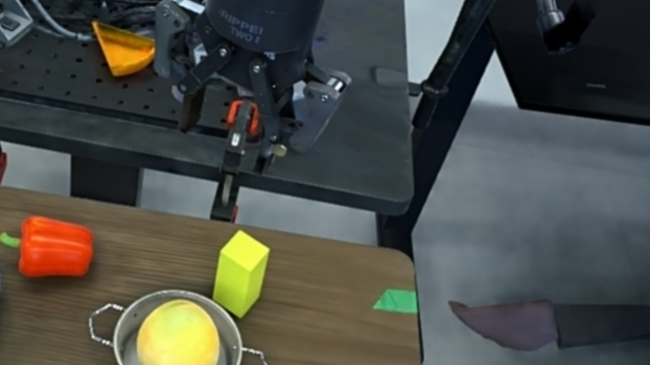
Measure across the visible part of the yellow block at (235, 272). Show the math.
True size ≈ 3.9 cm
Edges: (218, 268), (262, 278)
Size in pixels = sqrt((262 - 218)^2 + (278 - 268)^2) = 45 px
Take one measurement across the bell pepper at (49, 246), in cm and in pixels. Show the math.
True size ≈ 6.4 cm
Edges: (12, 246), (91, 246)
Size in pixels = 91 - 12 = 79 px
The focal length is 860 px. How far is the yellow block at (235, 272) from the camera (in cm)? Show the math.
Depth = focal length * true size / size in pixels = 860 * 3.9 / 45 = 74.5 cm
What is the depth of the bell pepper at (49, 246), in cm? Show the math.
Depth = focal length * true size / size in pixels = 860 * 6.4 / 79 = 69.7 cm
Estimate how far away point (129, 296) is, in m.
0.724
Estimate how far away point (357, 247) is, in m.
0.810
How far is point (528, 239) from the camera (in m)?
1.861
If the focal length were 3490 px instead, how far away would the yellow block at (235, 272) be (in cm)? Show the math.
Depth = focal length * true size / size in pixels = 3490 * 3.9 / 45 = 302.5 cm
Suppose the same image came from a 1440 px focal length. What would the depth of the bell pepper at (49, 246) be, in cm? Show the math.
Depth = focal length * true size / size in pixels = 1440 * 6.4 / 79 = 116.7 cm
